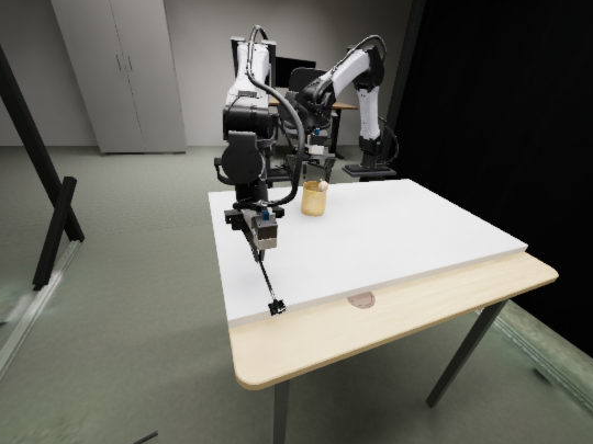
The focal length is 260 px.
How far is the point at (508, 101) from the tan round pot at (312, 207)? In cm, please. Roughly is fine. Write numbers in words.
One hundred sixty-four centimetres.
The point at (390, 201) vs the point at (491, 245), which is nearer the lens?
The point at (491, 245).
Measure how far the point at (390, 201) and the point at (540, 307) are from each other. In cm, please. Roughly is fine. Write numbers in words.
One hundred thirty centimetres.
